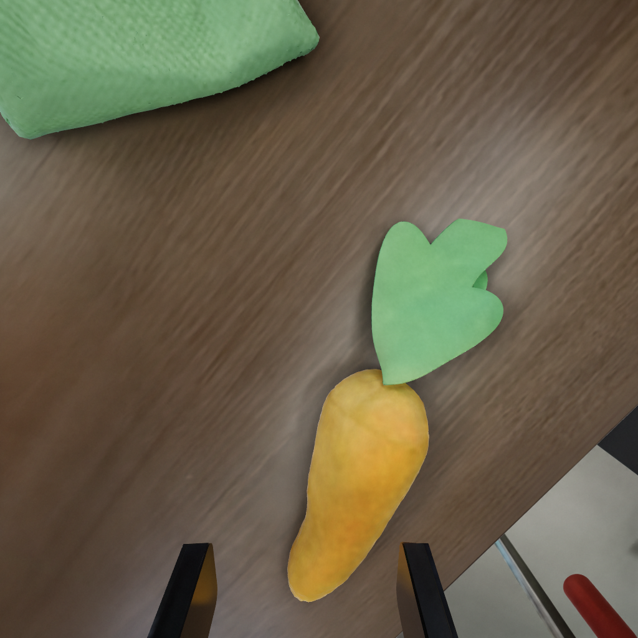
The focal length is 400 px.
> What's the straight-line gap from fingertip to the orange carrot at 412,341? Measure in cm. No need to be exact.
7
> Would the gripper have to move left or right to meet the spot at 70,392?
left
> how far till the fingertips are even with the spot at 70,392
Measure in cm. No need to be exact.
5
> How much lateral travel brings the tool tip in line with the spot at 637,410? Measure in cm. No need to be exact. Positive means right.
29
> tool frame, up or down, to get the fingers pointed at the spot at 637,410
down
